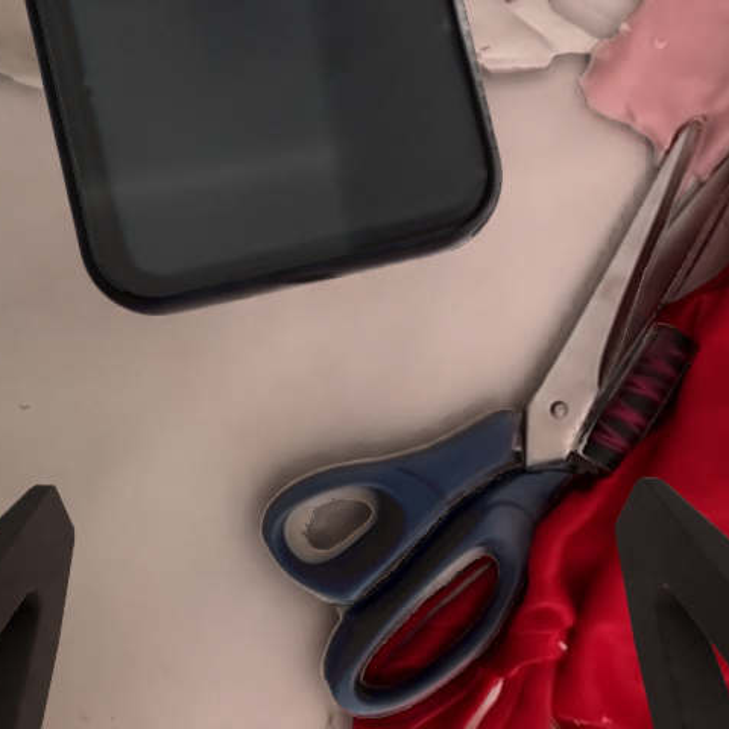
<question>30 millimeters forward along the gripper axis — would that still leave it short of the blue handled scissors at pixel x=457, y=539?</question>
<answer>yes</answer>
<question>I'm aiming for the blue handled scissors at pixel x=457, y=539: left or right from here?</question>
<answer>right</answer>
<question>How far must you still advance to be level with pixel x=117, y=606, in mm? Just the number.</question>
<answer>61</answer>
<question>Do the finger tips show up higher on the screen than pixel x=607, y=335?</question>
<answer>no</answer>
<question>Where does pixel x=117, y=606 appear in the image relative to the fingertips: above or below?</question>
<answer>below</answer>
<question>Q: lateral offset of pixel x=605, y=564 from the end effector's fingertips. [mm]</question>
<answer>right 89</answer>
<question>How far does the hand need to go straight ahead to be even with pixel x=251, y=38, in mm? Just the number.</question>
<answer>75</answer>
